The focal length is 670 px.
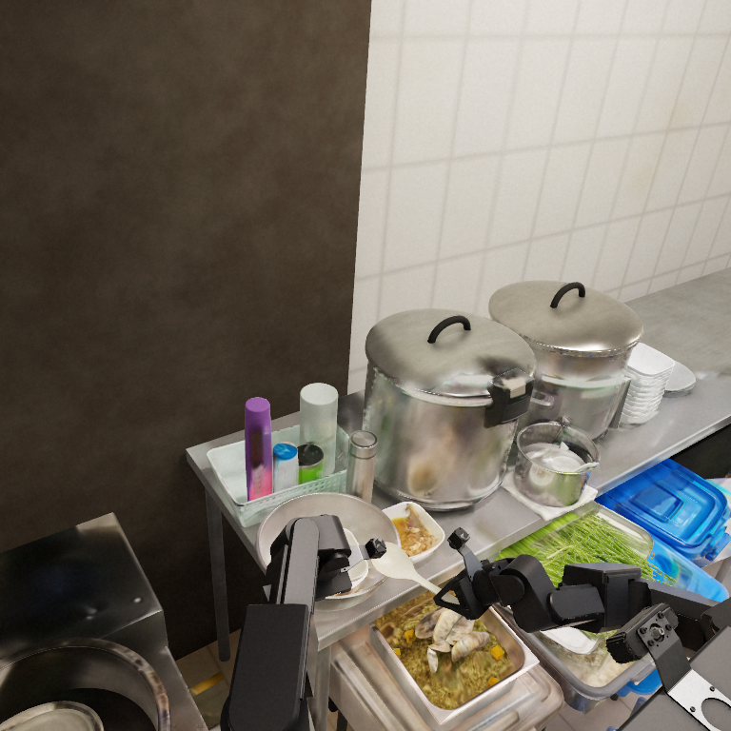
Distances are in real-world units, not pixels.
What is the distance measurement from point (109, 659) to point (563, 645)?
0.957 meters

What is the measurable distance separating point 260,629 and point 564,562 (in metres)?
1.061

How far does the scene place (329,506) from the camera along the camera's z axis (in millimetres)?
1476

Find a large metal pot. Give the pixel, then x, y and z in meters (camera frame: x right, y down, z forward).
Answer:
(455, 444), at (0.197, 0.174, 1.471)

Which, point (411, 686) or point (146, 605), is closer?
point (146, 605)

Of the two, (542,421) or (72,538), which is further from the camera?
(542,421)

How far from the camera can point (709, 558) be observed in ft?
6.493

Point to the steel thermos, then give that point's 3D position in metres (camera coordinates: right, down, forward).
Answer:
(357, 461), at (-0.018, 0.207, 1.452)

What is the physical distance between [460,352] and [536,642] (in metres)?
0.661

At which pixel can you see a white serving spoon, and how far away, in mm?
[389,565], 1247 mm

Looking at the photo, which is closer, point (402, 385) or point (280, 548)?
point (280, 548)

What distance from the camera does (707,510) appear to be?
210.2 cm

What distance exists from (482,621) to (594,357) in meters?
0.672

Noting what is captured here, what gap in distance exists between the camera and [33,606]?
4.049ft

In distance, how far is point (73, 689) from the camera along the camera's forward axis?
1.134 metres

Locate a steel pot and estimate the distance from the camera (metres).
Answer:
[546, 486], 1.605 metres

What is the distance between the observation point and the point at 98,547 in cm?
136.1

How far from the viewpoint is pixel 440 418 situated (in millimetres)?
1435

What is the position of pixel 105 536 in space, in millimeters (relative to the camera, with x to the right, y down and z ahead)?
(-539, 354, 1387)

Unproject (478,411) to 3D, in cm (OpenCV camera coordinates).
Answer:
(24.1, 9.8, 143.0)

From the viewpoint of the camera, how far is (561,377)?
5.430 feet
